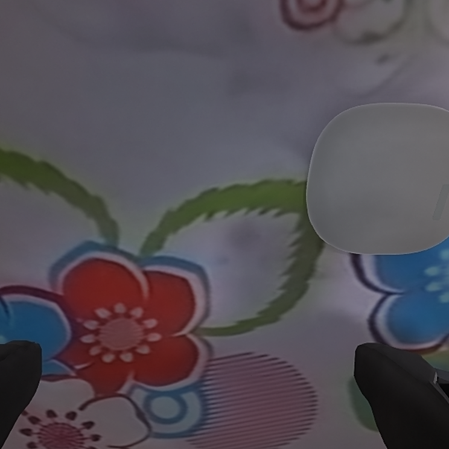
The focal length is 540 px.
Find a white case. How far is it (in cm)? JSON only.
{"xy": [386, 165], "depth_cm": 14.3}
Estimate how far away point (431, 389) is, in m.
0.09
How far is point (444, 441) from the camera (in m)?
0.08
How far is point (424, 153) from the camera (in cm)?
14.2
